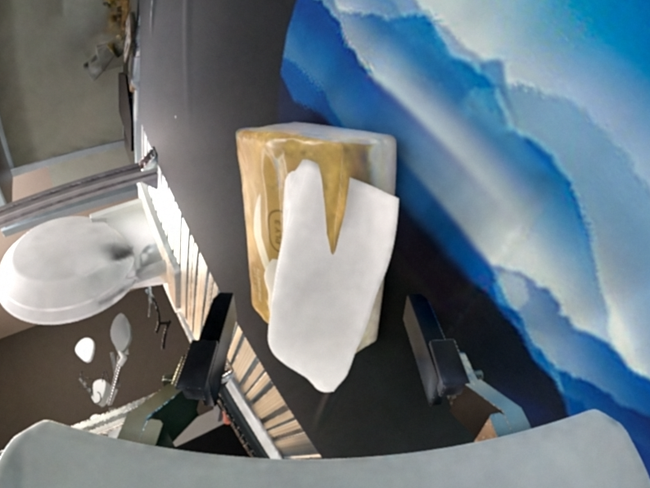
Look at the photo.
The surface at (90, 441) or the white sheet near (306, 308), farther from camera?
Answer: the white sheet near (306, 308)
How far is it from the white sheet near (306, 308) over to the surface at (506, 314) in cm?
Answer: approximately 10.2 centimetres
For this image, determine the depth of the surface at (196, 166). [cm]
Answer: approximately 41.5 centimetres
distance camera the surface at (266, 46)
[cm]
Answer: approximately 22.9 centimetres
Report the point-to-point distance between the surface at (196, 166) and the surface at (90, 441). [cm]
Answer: approximately 39.7 centimetres
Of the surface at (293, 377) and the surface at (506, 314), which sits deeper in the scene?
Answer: the surface at (293, 377)
